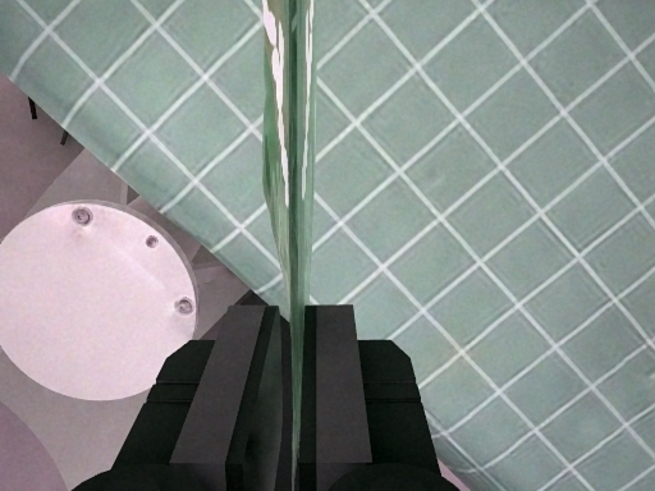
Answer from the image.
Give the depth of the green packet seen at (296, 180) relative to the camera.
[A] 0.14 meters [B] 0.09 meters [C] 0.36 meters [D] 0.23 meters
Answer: [A]
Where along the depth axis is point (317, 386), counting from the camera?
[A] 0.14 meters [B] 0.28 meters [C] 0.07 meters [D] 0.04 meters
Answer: [C]
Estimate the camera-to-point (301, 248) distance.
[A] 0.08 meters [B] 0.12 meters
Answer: [A]
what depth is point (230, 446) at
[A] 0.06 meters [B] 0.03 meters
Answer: [A]
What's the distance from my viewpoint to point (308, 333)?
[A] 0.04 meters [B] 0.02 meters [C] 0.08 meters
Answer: [C]
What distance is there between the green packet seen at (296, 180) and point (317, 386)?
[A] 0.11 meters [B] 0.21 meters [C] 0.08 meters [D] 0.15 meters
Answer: [C]
